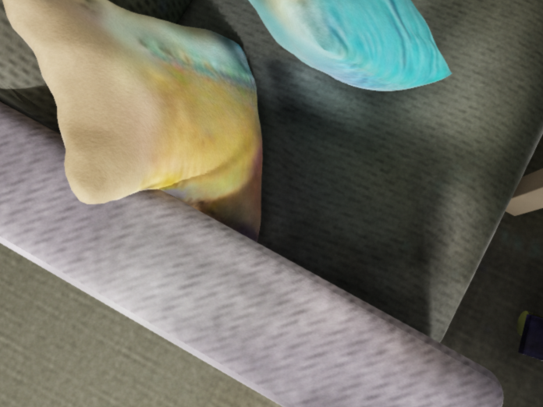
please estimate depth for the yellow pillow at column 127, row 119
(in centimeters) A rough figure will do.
48cm
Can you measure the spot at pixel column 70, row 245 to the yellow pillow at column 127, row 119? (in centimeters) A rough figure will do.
13cm
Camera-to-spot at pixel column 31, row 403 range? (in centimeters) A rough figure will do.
110cm
